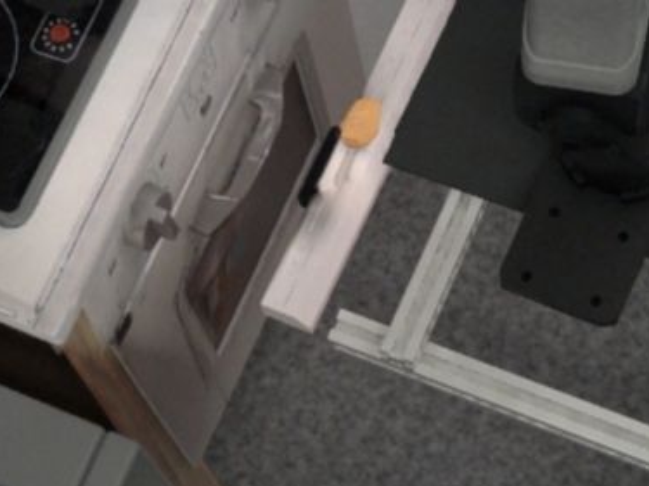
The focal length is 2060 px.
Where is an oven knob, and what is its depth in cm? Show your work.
Position in the image: (142, 223)
Opposite edges: (141, 248), (168, 192)
Size in pixels = sqrt((168 - 141)**2 + (248 - 192)**2) = 62 px
True size ~ 3.9 cm
Distance from the camera = focal length * true size / size in pixels = 2060 * 3.9 / 62 = 129.6 cm
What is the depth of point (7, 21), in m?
1.25
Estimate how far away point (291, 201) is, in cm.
156.4
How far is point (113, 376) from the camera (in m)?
1.34
